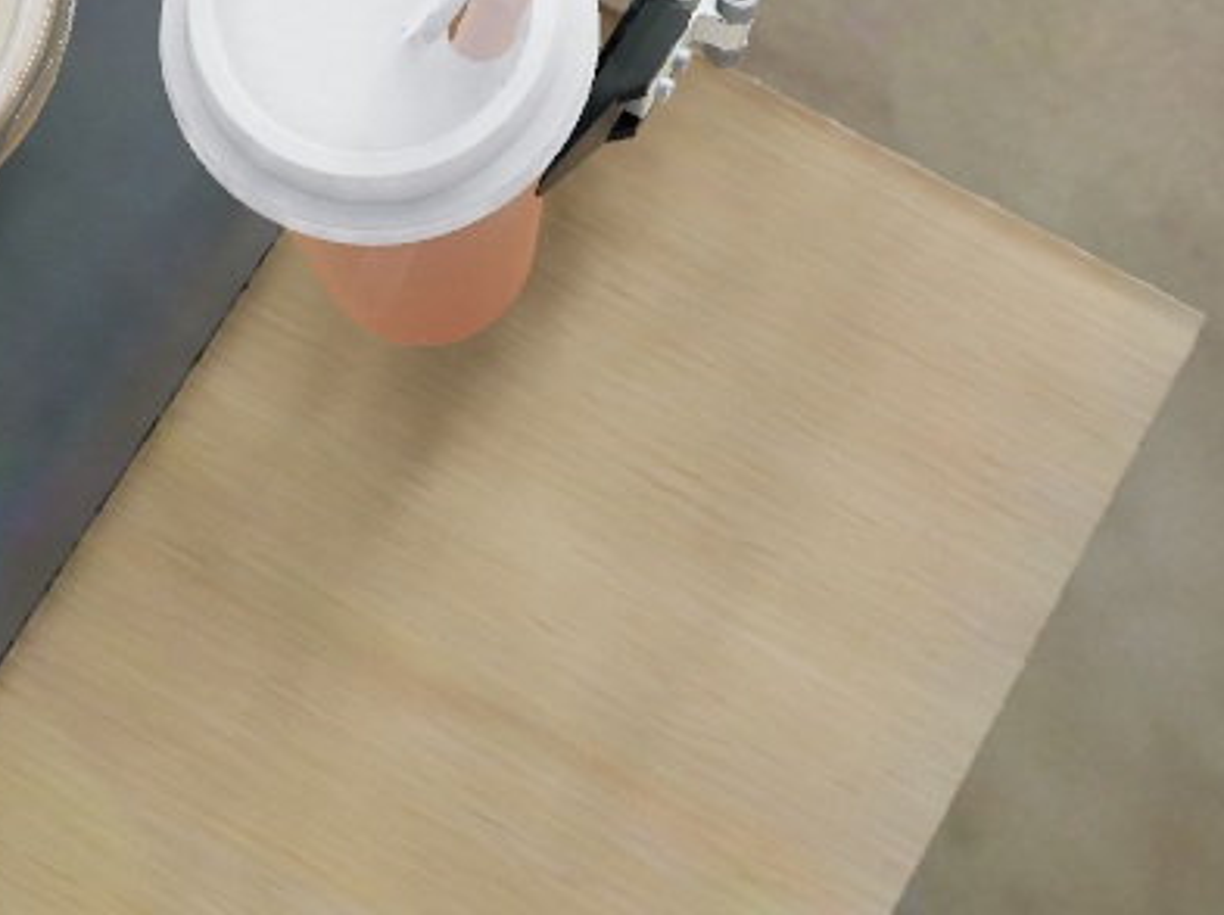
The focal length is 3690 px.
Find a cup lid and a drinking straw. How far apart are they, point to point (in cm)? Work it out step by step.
Cup lid: pixel (316, 17), depth ≈ 76.2 cm
Drinking straw: pixel (484, 32), depth ≈ 74.9 cm
Offset across the image ≈ 3.5 cm
Depth offset = 76.2 - 74.9 = 1.3 cm
Total distance = √(offset across the image² + depth offset²) = √(3.5² + 1.3²) = 3.7 cm
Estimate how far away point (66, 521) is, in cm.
93.0
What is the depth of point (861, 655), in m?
0.915
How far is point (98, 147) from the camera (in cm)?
96.0
